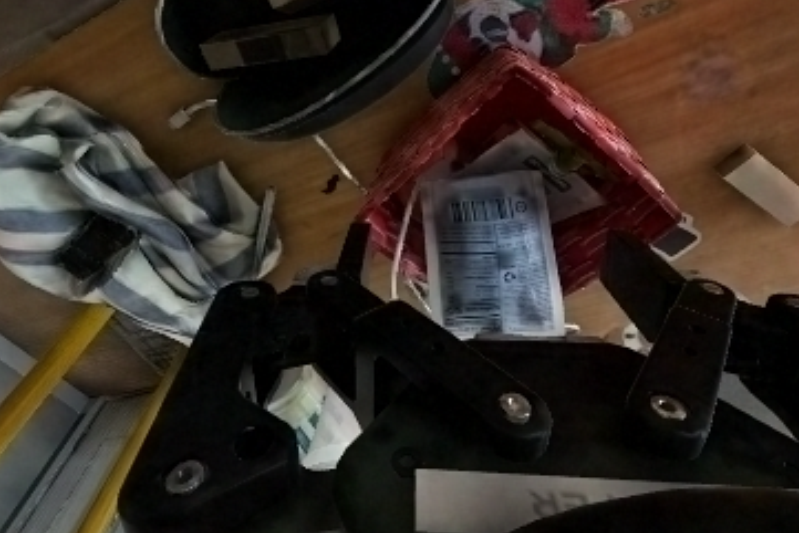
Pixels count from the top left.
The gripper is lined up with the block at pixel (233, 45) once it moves 12.5 cm left and 6.7 cm up.
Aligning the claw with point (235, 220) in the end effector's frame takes 16.3 cm left and 6.3 cm down.
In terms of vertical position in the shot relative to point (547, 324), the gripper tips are further up.
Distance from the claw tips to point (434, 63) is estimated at 14.7 cm.
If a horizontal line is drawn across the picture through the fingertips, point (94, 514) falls below it.
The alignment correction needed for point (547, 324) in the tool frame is 5.7 cm right and 9.3 cm down.
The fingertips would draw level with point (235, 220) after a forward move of 15.9 cm.
